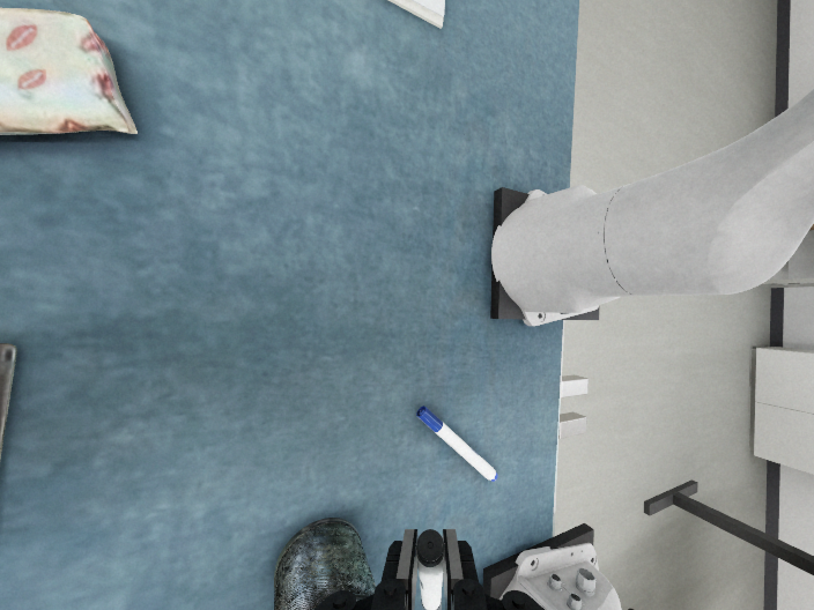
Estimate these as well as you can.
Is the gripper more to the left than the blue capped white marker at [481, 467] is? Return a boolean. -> True
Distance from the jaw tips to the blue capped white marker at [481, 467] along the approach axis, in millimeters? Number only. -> 238
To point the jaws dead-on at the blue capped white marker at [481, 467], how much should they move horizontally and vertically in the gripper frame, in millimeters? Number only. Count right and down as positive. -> [63, 48]
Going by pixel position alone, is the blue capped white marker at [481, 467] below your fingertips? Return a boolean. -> False
